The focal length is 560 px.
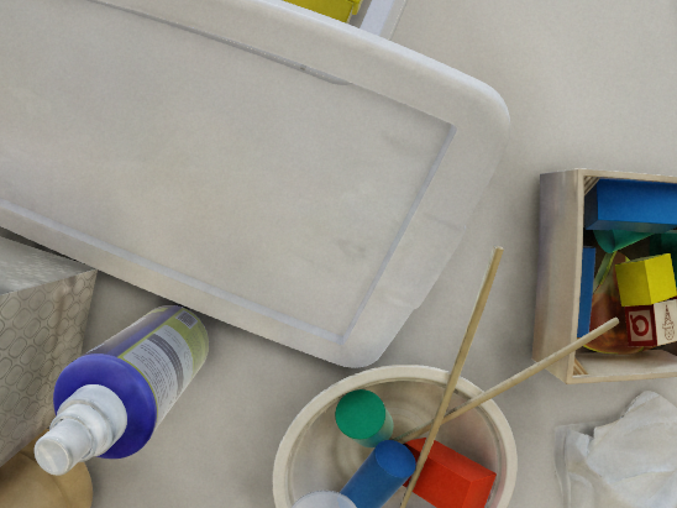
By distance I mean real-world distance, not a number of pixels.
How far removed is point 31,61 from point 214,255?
0.157 metres

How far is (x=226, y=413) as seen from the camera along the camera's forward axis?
0.368 m

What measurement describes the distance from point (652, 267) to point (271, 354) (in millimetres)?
260

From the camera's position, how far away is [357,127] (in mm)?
256

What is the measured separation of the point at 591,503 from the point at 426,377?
207 mm

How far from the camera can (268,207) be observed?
0.295 meters

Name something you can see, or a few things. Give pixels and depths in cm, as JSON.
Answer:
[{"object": "white lid", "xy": [67, 103], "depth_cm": 27.6}]

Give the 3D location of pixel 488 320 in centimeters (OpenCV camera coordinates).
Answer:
(10.3, 4.5, 36.9)

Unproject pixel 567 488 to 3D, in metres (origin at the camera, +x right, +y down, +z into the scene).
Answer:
(0.181, 0.181, 0.382)

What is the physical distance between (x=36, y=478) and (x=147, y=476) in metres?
0.089

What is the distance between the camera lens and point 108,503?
14.61 inches

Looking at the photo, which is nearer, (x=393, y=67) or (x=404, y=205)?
(x=393, y=67)

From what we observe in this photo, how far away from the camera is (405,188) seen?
0.890ft

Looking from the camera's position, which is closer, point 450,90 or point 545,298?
point 450,90

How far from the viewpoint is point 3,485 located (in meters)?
0.276

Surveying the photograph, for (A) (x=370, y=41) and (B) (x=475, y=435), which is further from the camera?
(B) (x=475, y=435)

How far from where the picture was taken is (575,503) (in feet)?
1.250

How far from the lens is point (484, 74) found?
1.165 ft
